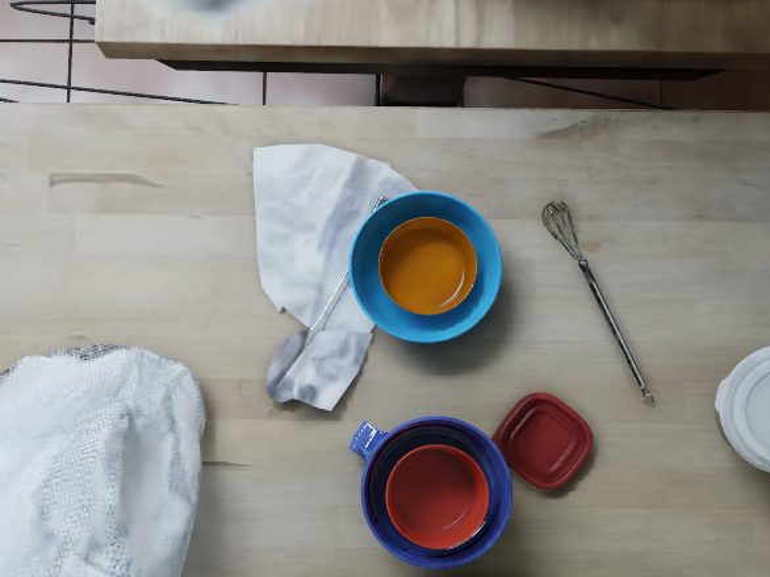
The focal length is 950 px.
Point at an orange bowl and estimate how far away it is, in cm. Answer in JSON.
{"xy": [442, 256], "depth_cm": 75.7}
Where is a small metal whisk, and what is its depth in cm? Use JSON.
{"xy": [602, 300], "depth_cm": 75.1}
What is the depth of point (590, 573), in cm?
73.8
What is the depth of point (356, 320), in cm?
75.9
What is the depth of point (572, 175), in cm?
76.8
